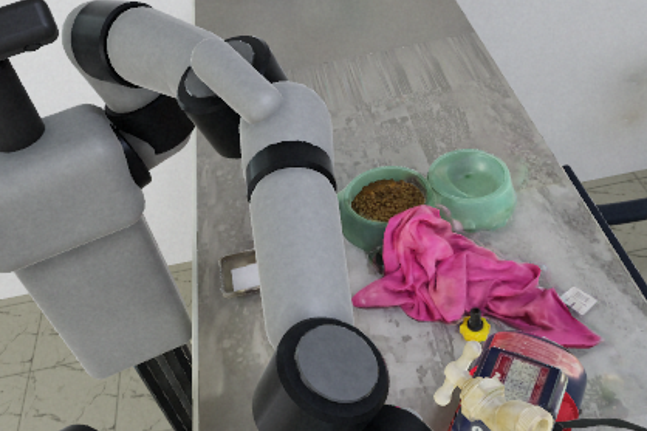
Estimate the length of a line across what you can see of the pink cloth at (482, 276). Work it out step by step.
True size ≈ 28.7 cm
Opposite edges: (382, 254), (595, 302)
Apparent size = √((595 - 382)² + (302 - 254)²) = 218 px
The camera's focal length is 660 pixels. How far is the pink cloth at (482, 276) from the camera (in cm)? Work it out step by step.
Distance = focal length × true size / apparent size = 660 × 28.7 / 218 = 86.9 cm
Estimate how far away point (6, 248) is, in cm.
73.2
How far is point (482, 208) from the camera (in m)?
0.96
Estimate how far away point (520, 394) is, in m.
0.63
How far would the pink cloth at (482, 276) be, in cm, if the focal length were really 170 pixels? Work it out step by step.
Distance = focal length × true size / apparent size = 170 × 28.7 / 218 = 22.4 cm
